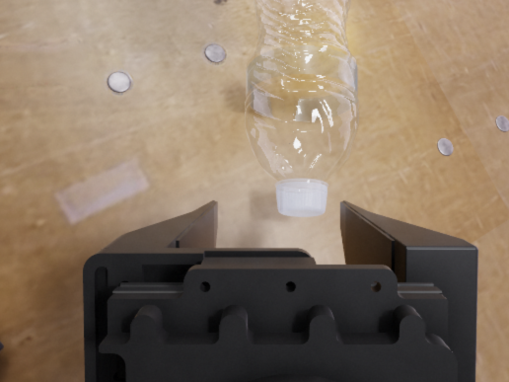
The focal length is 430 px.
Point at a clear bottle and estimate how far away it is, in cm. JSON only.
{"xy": [307, 49], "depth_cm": 22.5}
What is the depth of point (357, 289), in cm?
10.0
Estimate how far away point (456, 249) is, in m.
0.118
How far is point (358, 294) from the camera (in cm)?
10.0
